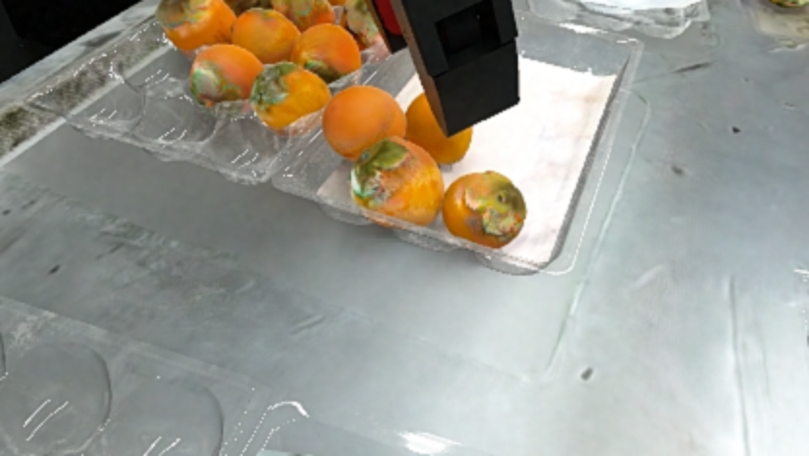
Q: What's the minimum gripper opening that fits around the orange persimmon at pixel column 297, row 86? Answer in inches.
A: 1.5 inches.
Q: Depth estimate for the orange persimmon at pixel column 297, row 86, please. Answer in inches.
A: 13.7 inches.
